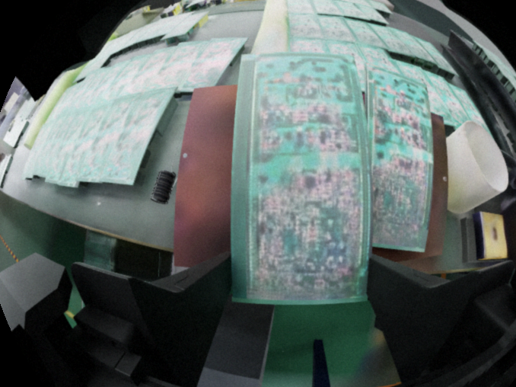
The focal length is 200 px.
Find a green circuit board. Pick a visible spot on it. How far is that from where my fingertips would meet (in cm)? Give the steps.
Where the fingertips would meet: at (295, 262), depth ~ 10.7 cm
Green circuit board: at (322, 241), depth ~ 9.3 cm
Ahead = object depth - fingertip depth = 9.3 - 10.7 = -1.4 cm
Right of the fingertips ~ 1.2 cm
Down from the fingertips ~ -1.4 cm
Total distance = sqrt(ahead**2 + right**2 + down**2) = sqrt((-1.4)**2 + 1.2**2 + (-1.4)**2) = 2.3 cm
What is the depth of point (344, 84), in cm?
9.5
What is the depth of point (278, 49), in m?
0.200
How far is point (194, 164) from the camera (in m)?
0.150
